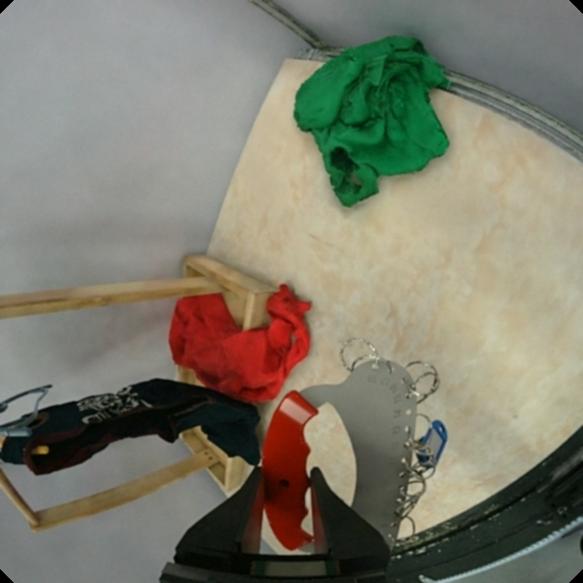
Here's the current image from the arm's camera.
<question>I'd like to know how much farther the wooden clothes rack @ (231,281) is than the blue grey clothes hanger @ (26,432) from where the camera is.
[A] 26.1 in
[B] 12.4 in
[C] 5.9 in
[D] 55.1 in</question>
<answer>B</answer>
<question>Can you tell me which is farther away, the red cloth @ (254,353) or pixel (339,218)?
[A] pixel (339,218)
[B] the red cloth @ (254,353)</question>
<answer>B</answer>
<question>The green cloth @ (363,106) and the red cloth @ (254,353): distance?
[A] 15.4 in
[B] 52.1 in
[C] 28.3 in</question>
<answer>A</answer>
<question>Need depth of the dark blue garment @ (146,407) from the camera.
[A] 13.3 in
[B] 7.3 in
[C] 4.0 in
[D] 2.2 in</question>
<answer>A</answer>
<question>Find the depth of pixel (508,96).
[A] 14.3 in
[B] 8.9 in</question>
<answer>B</answer>
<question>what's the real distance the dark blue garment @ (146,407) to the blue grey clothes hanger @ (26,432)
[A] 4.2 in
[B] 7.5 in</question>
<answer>B</answer>
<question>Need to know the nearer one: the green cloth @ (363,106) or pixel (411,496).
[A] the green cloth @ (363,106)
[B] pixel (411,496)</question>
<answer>B</answer>
